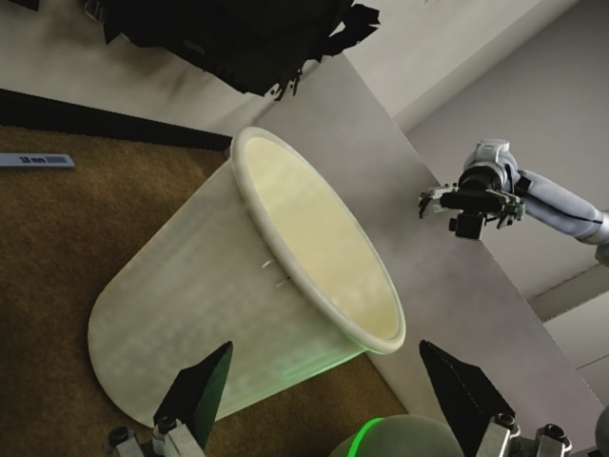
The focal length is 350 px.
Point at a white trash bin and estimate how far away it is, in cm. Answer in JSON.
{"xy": [265, 228], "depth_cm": 23.9}
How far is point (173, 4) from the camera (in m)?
0.351
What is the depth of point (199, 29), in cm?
39.5
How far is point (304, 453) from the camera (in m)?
0.518
